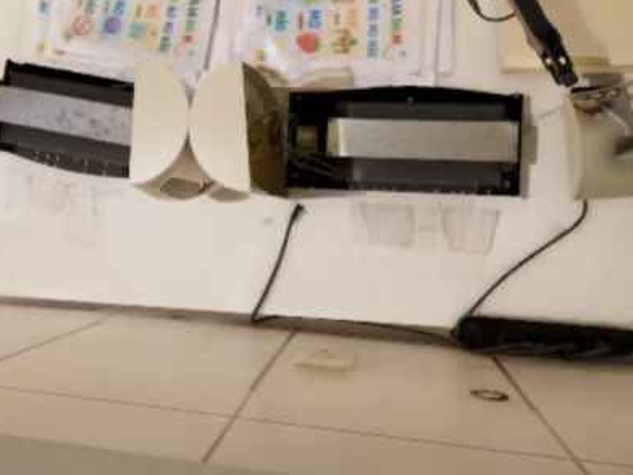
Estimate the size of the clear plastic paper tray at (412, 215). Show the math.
Real span ≈ 18.9 cm
Edge pixels: (350, 212), (471, 216)
Span in the image = √((471 − 350)² + (216 − 212)²) = 121 px
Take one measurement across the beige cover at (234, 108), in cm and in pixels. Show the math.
Real span ≈ 16.0 cm
Edge pixels: (231, 61), (240, 190)
Span in the image = √((240 − 231)² + (190 − 61)²) = 129 px
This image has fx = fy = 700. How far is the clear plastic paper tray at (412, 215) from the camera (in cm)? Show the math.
Depth = focal length × real span ÷ span in the image = 700 × 18.9 ÷ 121 = 109.3 cm
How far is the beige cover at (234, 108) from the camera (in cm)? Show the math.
Depth = focal length × real span ÷ span in the image = 700 × 16.0 ÷ 129 = 86.8 cm
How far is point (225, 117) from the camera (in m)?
0.87
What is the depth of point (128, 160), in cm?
123.1
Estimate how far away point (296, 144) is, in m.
1.19
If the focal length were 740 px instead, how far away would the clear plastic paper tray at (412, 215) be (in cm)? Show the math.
Depth = focal length × real span ÷ span in the image = 740 × 18.9 ÷ 121 = 115.6 cm
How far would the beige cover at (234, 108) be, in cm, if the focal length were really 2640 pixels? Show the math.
Depth = focal length × real span ÷ span in the image = 2640 × 16.0 ÷ 129 = 327.4 cm
